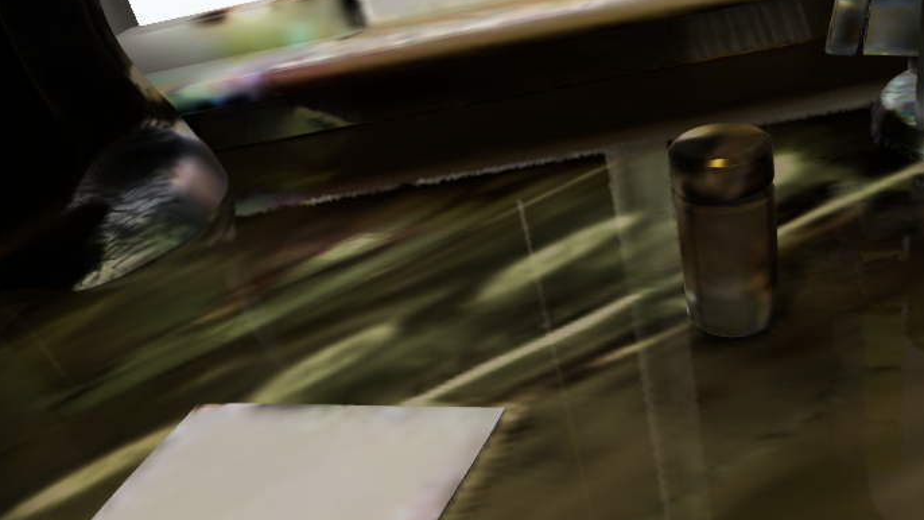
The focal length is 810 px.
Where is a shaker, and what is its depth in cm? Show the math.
Position in the image: (717, 209)
Edge pixels: (718, 124), (733, 336)
Size in pixels = sqrt((733 - 718)^2 + (336 - 124)^2) = 213 px
True size ≈ 9.9 cm
Distance = focal length * true size / size in pixels = 810 * 9.9 / 213 = 37.6 cm
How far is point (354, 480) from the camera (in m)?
0.36
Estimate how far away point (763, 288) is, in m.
0.37
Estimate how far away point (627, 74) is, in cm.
74.2
